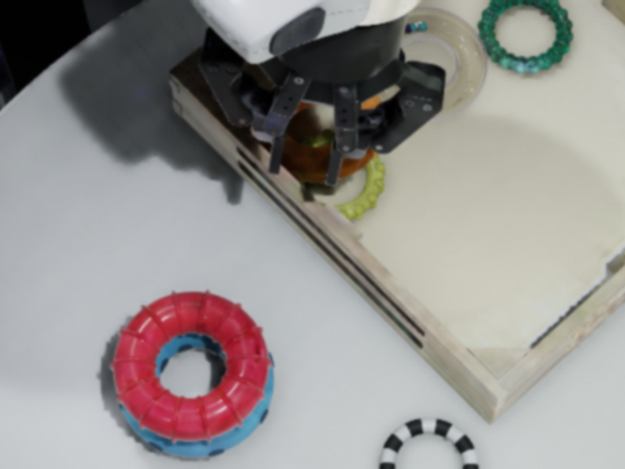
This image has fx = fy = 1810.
In terms of distance to the camera, between the point at column 175, row 18 and the red ring at column 203, row 425 the larger belongs to the point at column 175, row 18.
The distance between the camera and the point at column 39, row 254 comes out to 46 inches.
Measured point to point, the red ring at column 203, row 425 and the striped ring at column 406, row 430 are 5 inches apart.
The green ring at column 496, row 11 is at a depth of 49 inches.
Seen from the camera, the striped ring at column 406, row 430 lies at a depth of 44 inches.
Along the camera's viewing axis, the point at column 287, row 338 is 45 inches out.
Seen from the camera, the point at column 384, row 422 lies at a depth of 45 inches.
The camera is separated from the point at column 455, row 314 by 46 inches.
